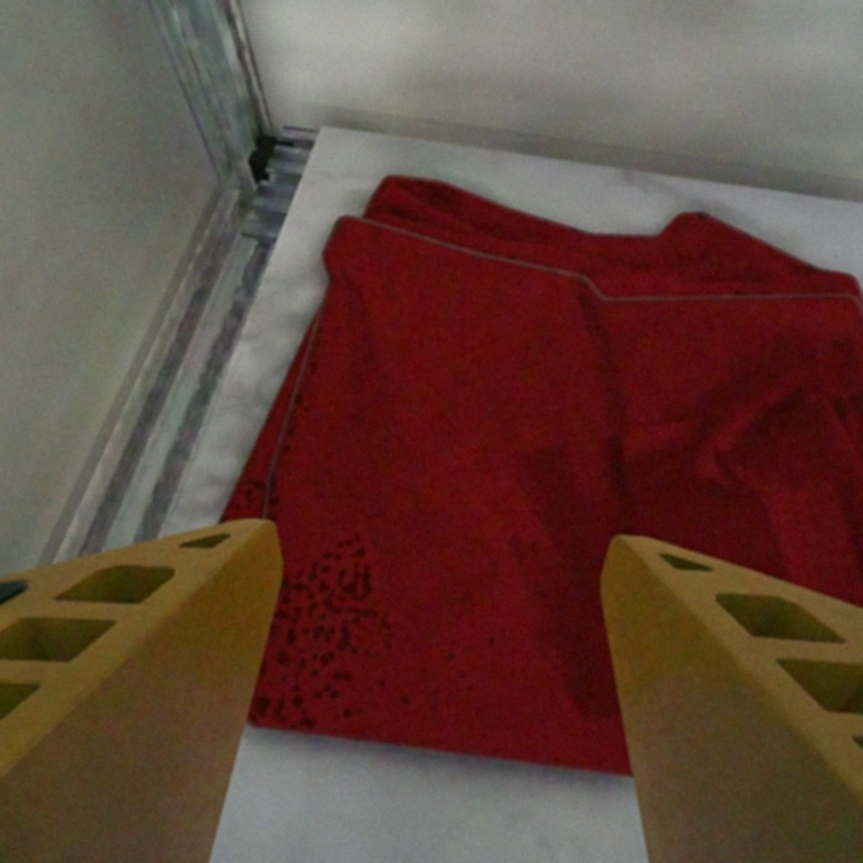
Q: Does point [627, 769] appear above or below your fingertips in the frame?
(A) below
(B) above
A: (A) below
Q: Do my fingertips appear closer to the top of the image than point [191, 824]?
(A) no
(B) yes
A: (B) yes
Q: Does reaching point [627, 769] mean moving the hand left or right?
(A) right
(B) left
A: (A) right
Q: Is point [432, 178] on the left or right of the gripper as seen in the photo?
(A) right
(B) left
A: (B) left
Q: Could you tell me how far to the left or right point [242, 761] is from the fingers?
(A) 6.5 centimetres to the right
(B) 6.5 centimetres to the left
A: (B) 6.5 centimetres to the left
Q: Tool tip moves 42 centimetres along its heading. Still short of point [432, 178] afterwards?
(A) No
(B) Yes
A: (A) No
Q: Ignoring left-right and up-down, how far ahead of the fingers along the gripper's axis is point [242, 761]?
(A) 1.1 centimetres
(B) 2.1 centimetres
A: (A) 1.1 centimetres
